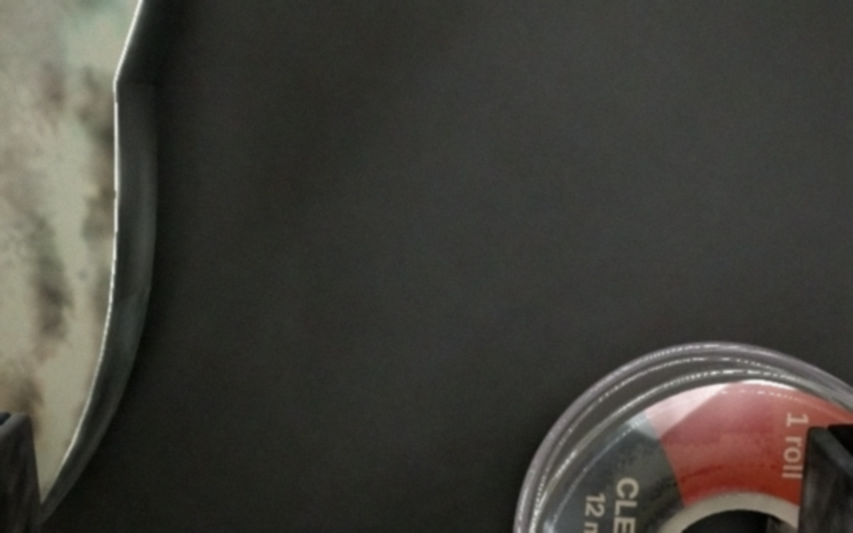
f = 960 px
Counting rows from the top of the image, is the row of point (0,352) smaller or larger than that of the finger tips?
smaller
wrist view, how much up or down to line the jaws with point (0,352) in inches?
up by 0.3 in
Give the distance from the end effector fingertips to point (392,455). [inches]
1.6 in
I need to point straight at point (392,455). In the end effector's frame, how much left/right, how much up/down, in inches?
left by 0.2 in / down by 0.6 in
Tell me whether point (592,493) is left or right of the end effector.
right
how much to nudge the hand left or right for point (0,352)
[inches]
left by 2.4 in
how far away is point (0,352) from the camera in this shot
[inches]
5.5 in
